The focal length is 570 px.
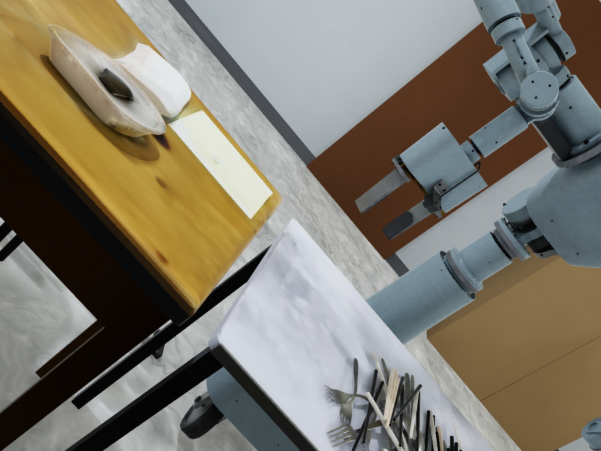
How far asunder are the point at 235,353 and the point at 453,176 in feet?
1.46

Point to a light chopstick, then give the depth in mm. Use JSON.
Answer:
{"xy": [380, 413], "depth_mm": 893}

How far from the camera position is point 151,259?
70.8 cm

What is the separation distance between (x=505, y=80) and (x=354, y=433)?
29.75 inches

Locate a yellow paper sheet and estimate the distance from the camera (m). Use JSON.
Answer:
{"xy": [213, 147], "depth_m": 1.045}

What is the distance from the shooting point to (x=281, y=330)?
867mm

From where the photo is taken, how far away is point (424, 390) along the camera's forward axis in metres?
1.17

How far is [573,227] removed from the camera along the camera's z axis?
127.1 cm

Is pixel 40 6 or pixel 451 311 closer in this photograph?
pixel 40 6

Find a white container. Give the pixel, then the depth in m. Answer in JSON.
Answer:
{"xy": [88, 60], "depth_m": 0.811}

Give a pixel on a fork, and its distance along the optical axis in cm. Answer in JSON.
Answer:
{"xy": [346, 407], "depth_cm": 87.1}

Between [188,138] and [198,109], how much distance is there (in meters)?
0.14

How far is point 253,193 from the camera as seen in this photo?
1060 mm

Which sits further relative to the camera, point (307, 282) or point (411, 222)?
point (307, 282)

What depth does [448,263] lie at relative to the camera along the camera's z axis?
1.52 meters

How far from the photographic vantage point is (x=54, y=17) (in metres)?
0.88

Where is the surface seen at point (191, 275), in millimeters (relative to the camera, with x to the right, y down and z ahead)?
(-144, 65, 750)

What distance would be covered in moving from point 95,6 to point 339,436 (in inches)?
33.02

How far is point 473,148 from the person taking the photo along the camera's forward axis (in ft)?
2.95

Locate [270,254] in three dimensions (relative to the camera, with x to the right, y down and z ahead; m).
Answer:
(-0.052, 0.051, 0.996)

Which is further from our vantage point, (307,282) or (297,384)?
(307,282)
